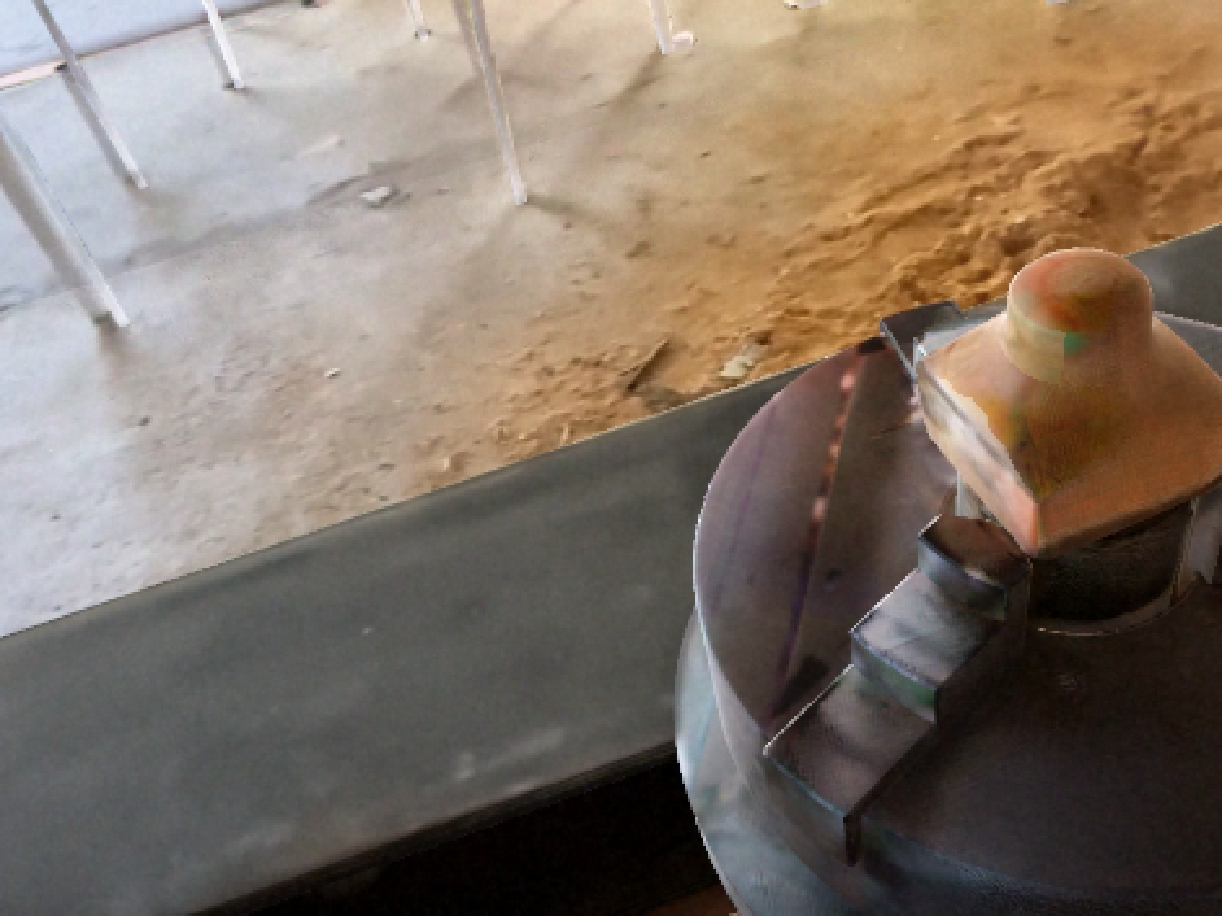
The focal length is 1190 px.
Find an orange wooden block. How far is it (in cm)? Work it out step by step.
Location: (1026, 432)
Edges: (975, 490), (1175, 334)
Size in the image = √((1175 - 975)² + (490 - 334)²) = 254 px
Real size ≈ 5.2 cm
Distance = focal length × real size / size in the image = 1190 × 5.2 / 254 = 24.4 cm
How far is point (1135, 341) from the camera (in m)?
0.231
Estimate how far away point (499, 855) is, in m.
0.489
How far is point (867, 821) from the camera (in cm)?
24.0
